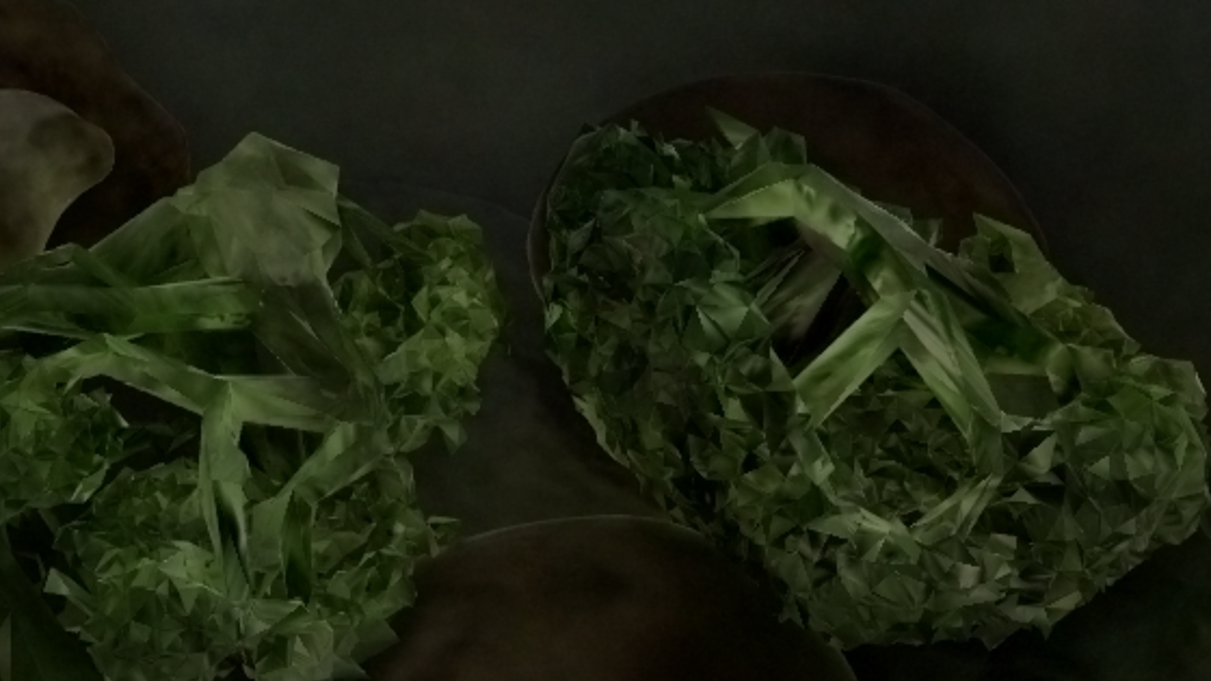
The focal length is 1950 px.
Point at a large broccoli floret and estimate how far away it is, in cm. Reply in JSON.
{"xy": [675, 336], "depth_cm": 15.7}
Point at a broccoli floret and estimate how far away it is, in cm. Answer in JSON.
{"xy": [249, 316], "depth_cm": 15.6}
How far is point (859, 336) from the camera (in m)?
0.153
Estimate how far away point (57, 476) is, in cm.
13.7
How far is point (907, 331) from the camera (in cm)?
15.3
